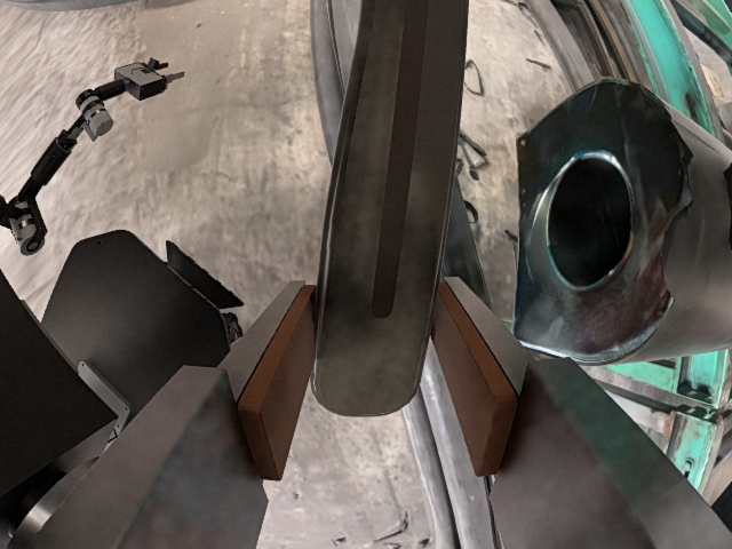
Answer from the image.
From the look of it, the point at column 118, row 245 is 57cm from the camera.
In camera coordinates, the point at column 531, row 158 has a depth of 20cm.
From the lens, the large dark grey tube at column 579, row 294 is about 15cm away.
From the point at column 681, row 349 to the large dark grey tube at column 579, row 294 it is 6cm.
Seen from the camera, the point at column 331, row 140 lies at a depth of 85cm.
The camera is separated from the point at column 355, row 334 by 7cm.
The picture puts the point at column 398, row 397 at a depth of 8cm.
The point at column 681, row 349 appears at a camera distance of 11cm.
